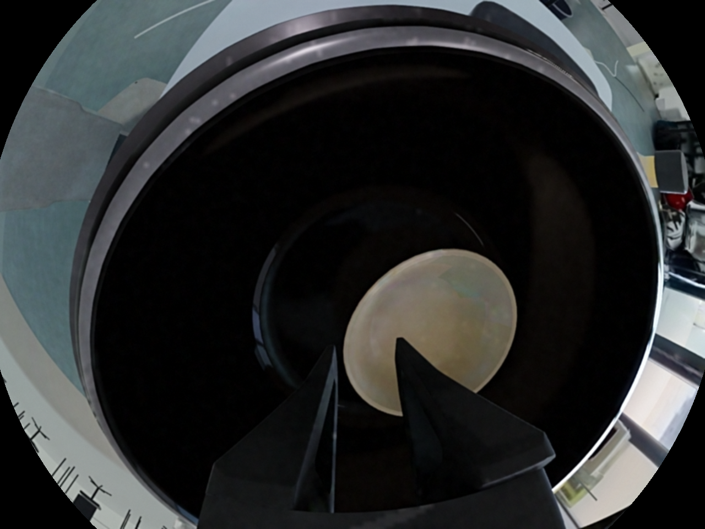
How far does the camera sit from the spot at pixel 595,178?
about 50 mm
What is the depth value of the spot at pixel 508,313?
about 148 mm
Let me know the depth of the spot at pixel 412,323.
about 182 mm
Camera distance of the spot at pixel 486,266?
about 138 mm
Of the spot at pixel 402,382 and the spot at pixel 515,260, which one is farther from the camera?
the spot at pixel 515,260
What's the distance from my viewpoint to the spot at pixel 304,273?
about 173 mm
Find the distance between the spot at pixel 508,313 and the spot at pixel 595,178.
about 119 mm
